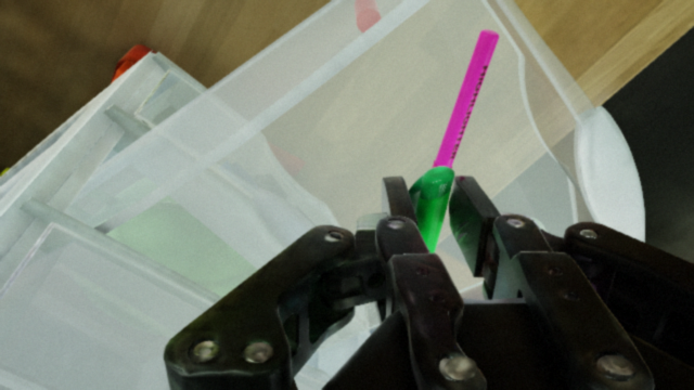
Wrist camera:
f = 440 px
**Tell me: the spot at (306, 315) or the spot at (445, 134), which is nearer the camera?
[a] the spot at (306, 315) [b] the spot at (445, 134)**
[a]

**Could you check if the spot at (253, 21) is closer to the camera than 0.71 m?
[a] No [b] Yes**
[b]

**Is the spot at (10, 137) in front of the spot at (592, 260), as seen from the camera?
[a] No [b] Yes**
[a]

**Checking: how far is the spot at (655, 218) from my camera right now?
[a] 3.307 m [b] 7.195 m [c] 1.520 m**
[c]

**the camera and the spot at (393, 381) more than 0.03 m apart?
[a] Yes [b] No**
[a]

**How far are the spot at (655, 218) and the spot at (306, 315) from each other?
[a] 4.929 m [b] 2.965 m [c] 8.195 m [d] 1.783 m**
[d]

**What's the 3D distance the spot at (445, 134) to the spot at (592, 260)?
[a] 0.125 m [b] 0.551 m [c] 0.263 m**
[a]

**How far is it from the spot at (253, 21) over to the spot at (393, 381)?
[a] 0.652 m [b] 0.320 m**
[b]

